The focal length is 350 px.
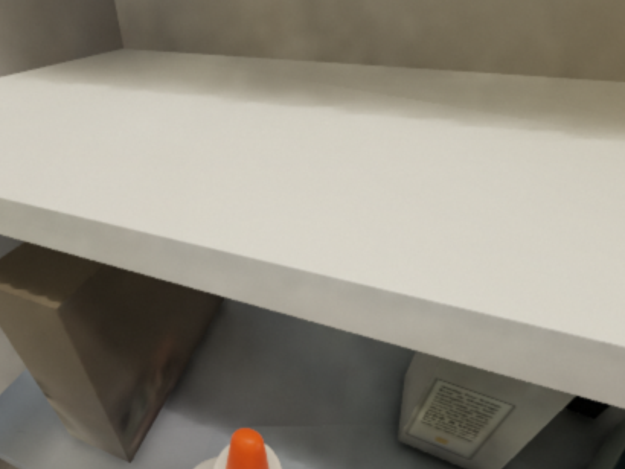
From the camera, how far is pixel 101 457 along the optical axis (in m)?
0.232

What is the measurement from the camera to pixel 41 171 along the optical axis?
104 mm

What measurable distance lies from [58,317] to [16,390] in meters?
0.203

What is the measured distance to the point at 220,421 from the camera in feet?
0.881

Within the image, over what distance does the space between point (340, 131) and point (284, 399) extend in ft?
0.757

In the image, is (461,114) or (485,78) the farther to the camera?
(485,78)

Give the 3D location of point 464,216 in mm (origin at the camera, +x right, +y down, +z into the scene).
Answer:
(40, -5, 107)

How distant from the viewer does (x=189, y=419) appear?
0.265 m

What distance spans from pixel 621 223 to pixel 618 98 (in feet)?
0.547

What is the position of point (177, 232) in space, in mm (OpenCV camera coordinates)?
(-37, -1, 86)

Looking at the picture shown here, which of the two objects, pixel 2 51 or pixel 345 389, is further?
pixel 345 389

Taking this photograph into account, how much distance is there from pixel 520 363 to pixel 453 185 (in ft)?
0.194

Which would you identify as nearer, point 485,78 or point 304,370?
point 485,78

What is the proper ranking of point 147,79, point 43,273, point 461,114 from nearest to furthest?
point 43,273 < point 461,114 < point 147,79

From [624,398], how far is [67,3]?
372 millimetres

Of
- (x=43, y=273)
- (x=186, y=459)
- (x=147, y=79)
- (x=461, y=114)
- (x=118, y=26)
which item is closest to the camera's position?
(x=43, y=273)

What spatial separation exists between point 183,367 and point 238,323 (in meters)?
0.070

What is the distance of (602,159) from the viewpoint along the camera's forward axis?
152 millimetres

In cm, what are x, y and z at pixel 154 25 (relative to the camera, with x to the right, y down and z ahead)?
(-15.1, -19.5, 29.3)

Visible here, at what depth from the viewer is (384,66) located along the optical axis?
28.8 centimetres

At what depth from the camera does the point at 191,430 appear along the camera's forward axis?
0.259 meters

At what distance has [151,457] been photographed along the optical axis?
23.9 centimetres

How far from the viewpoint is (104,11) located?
277 mm
